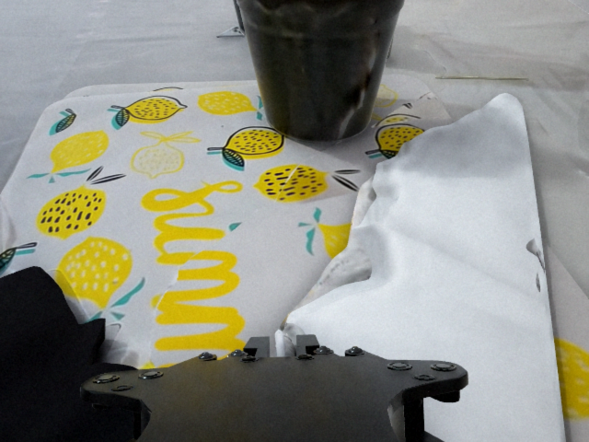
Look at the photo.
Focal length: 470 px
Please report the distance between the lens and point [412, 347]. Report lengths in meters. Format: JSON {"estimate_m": 0.18}
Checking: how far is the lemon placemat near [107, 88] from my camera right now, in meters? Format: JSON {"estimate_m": 0.38}
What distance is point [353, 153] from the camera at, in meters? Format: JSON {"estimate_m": 0.31}
